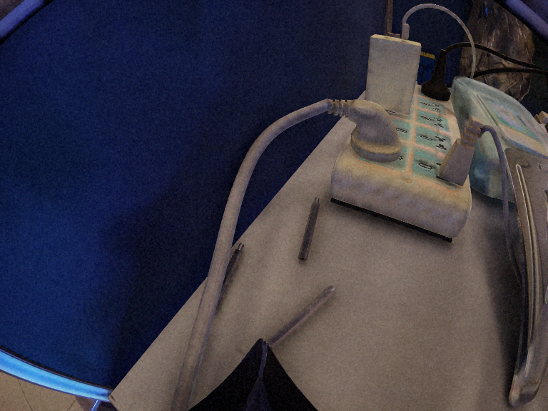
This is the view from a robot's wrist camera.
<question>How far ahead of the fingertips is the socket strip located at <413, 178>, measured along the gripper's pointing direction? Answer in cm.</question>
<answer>Roughly 5.3 centimeters</answer>
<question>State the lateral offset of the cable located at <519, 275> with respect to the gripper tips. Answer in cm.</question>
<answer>Right by 15.9 centimeters</answer>
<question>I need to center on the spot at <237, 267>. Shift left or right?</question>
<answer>Left</answer>
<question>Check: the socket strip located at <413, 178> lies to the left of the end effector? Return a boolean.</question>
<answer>False</answer>
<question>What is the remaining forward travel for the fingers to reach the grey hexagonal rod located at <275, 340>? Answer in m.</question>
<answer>Roughly 0.018 meters</answer>
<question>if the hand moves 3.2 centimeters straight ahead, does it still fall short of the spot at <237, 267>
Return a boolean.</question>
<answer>True</answer>
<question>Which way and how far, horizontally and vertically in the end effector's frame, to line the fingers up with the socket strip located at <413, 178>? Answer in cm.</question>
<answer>Right by 9.0 centimeters, then up by 7.3 centimeters</answer>
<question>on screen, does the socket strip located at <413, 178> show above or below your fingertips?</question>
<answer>Above</answer>
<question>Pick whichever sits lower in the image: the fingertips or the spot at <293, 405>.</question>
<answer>The spot at <293, 405></answer>
